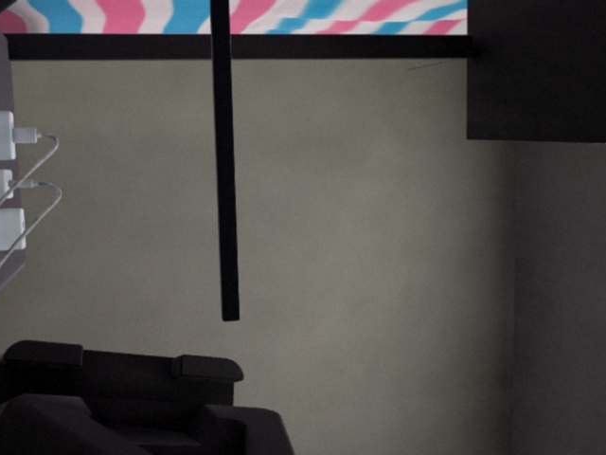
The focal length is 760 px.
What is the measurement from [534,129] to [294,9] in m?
0.688

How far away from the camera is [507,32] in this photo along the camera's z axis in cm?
135.3

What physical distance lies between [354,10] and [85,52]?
27.45 inches

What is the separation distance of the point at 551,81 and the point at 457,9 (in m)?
0.635

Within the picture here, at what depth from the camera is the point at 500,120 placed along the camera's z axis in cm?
139.3

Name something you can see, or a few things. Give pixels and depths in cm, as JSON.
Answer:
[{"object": "white usb plug", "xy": [18, 136], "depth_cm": 69.0}]

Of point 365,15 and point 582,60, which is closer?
point 582,60

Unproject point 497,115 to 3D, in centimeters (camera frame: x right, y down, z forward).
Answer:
(36.0, -20.7, 140.2)

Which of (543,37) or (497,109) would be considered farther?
(497,109)

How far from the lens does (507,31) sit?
1.349 meters

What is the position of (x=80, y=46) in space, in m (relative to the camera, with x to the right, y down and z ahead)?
(-0.387, -0.313, 1.310)

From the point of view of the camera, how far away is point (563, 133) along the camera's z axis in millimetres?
1199

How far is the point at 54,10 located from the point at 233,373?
1646mm

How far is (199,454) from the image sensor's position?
0.170m

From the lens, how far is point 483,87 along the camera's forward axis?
4.758 feet

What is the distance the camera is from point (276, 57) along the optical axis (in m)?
1.393

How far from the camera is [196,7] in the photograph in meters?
1.685

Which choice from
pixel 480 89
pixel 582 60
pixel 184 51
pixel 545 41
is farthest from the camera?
pixel 480 89
